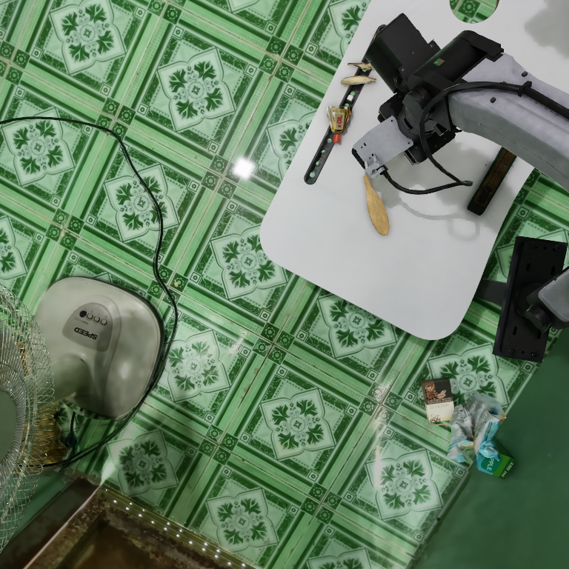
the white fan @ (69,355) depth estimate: 0.965 m.
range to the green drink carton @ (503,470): 0.861 m.
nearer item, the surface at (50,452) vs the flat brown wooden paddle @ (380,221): The flat brown wooden paddle @ (380,221).
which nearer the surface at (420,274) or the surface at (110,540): The surface at (420,274).
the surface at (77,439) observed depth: 1.077 m.
